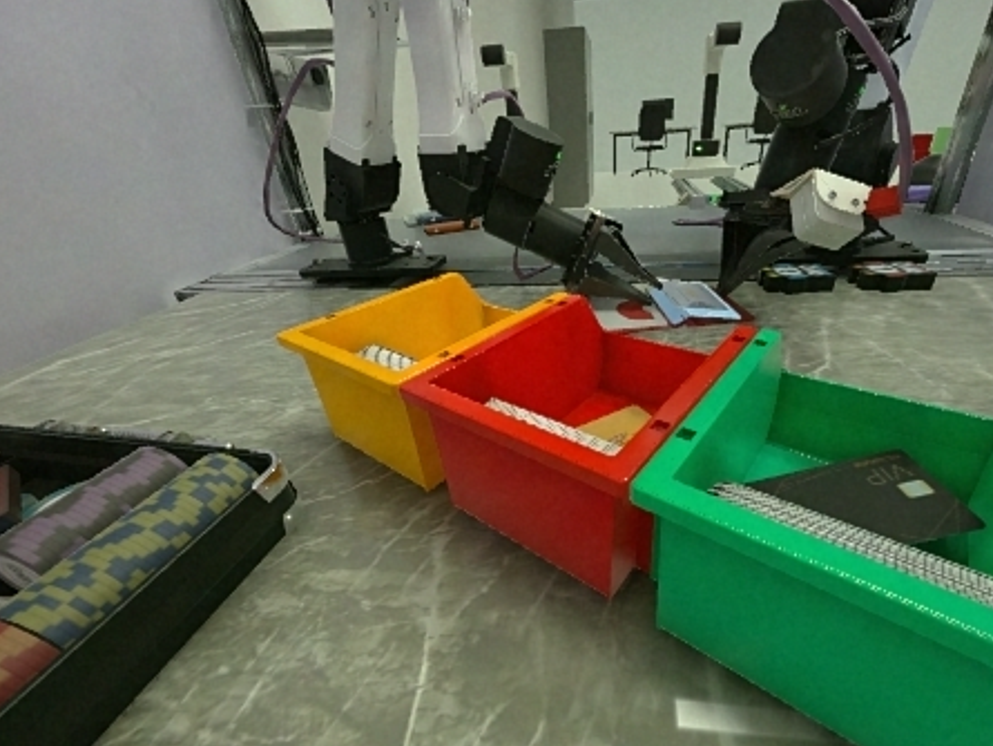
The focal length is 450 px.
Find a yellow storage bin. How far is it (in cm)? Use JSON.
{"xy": [405, 436], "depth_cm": 24.2}
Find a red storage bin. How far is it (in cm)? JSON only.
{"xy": [574, 532], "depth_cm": 18.5}
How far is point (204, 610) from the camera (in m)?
0.193
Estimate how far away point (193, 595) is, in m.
0.189
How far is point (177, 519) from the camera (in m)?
0.199
